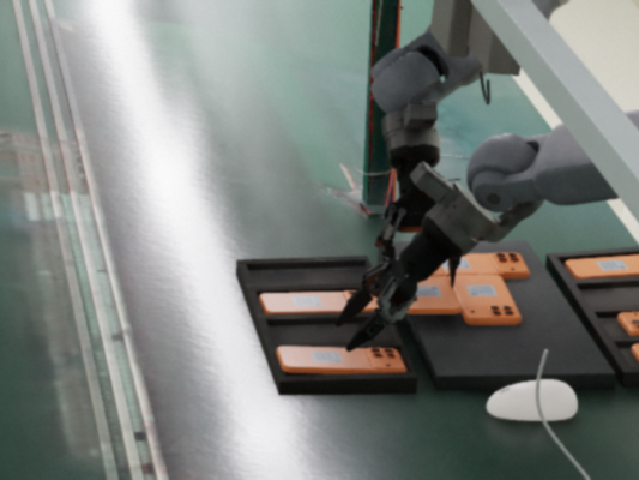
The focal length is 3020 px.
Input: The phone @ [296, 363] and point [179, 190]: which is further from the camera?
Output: point [179, 190]
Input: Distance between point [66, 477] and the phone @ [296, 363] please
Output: 0.43 m
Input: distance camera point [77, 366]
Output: 3.92 m
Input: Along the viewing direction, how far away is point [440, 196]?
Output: 3.85 m
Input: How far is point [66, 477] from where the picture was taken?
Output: 3.58 m
